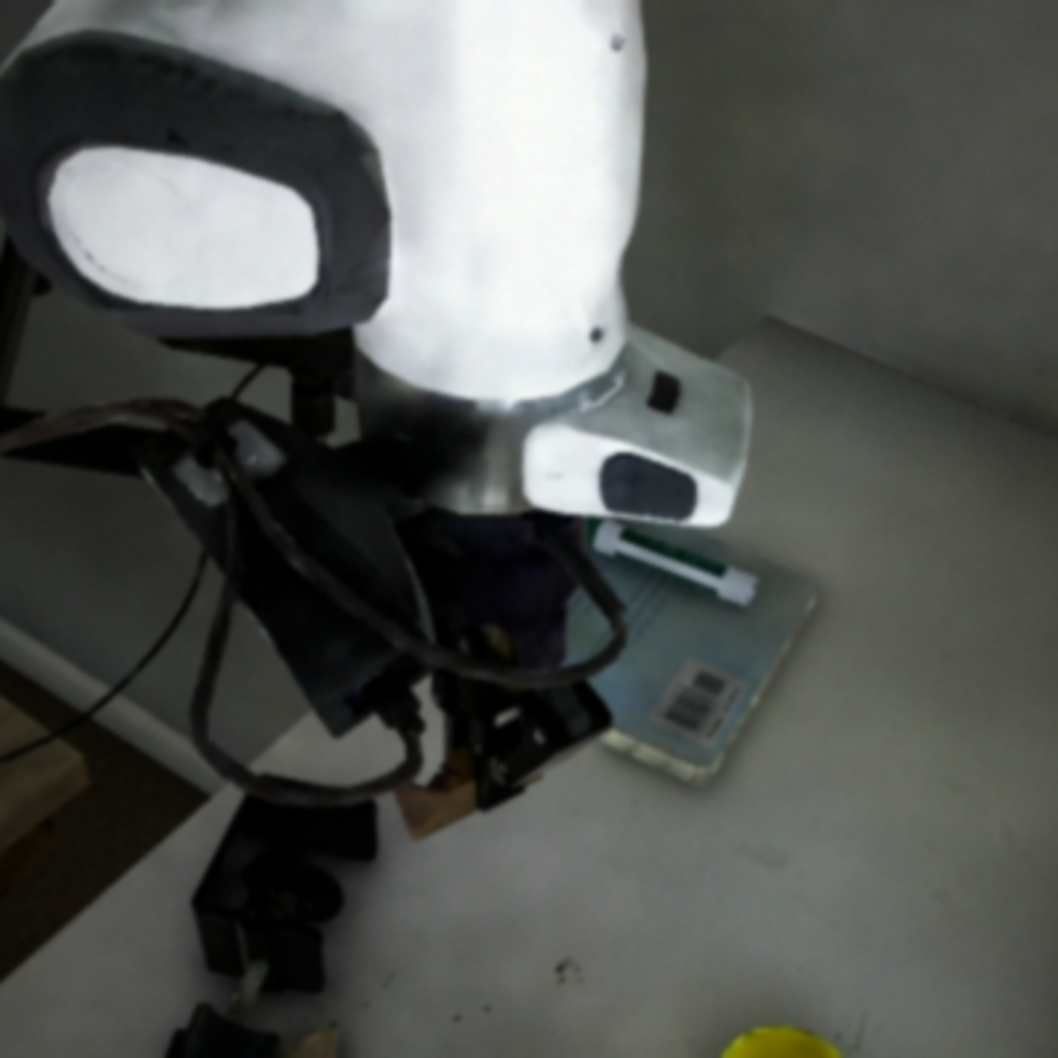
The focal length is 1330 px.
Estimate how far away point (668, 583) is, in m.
0.751
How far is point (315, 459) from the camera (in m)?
0.432
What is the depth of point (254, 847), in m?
0.583
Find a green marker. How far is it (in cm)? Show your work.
Location: (697, 574)
Opposite edges: (597, 532), (755, 593)
Size in pixels = √((755 - 597)² + (593 - 532)²) = 169 px
True size ≈ 9.5 cm
Distance = focal length × true size / size in pixels = 1330 × 9.5 / 169 = 74.8 cm
